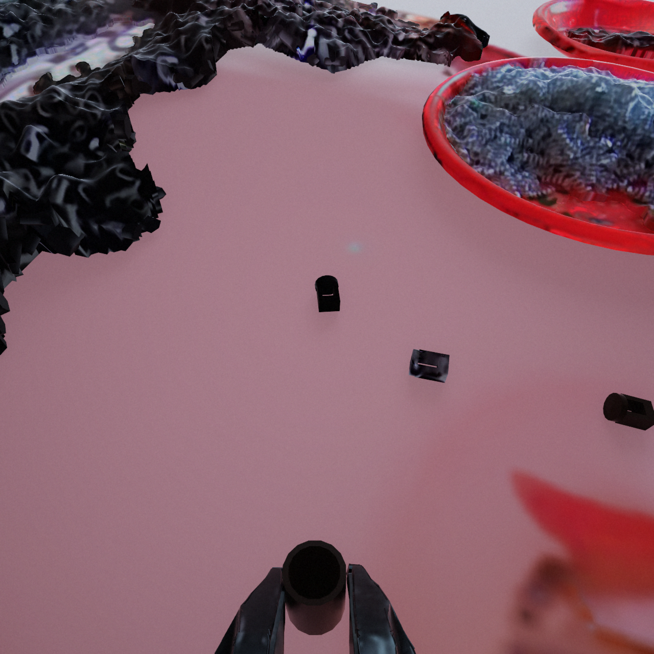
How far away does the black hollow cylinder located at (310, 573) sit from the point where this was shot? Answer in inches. Its depth is about 4.9in.
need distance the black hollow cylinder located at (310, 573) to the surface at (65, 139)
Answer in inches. I'd say 10.5in.
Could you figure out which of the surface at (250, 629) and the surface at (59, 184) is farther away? The surface at (59, 184), I'd say.
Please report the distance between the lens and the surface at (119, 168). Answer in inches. Somewhere near 10.4in.
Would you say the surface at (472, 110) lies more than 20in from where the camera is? no
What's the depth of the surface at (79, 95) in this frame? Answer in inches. About 12.4in.
